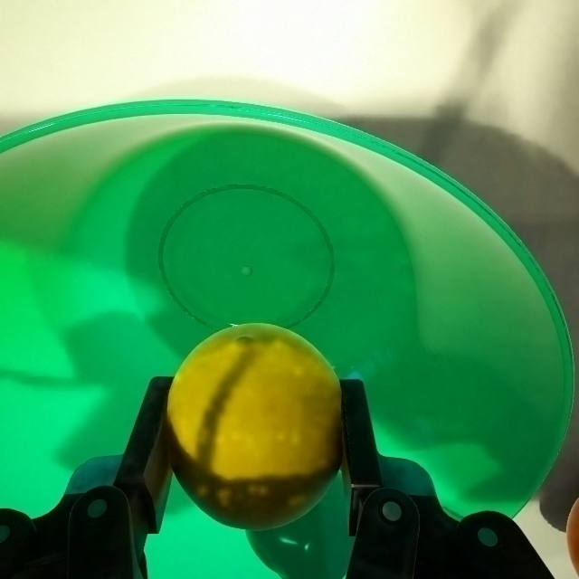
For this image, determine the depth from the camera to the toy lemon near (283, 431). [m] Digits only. 0.117
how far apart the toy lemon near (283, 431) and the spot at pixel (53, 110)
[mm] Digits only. 120
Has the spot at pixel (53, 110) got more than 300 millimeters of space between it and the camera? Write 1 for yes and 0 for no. 0
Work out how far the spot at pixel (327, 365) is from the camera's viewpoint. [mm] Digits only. 135
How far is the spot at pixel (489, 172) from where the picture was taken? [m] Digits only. 0.161
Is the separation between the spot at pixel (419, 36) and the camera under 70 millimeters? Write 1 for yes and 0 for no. 0
